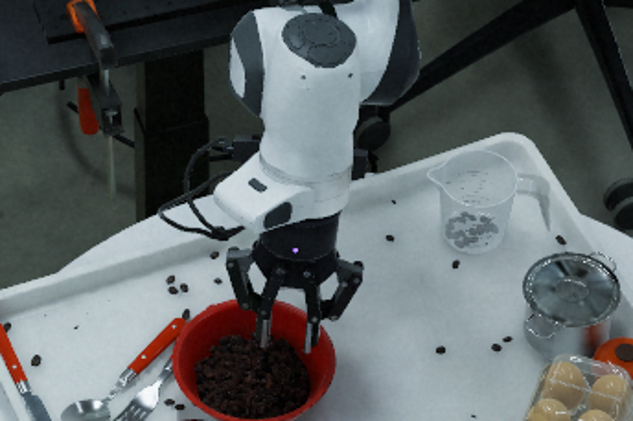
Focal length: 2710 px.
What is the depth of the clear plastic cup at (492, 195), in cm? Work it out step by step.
Physical size ~ 11.7 cm
Edge pixels: (440, 210), (548, 181)
Size in the image = sqrt((548 - 440)**2 + (210 - 181)**2) = 112 px
Depth = focal length * physical size / size in the image = 2710 * 11.7 / 112 = 283.1 cm
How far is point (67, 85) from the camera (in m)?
4.051
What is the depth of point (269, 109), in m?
2.495
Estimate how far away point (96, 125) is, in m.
3.039
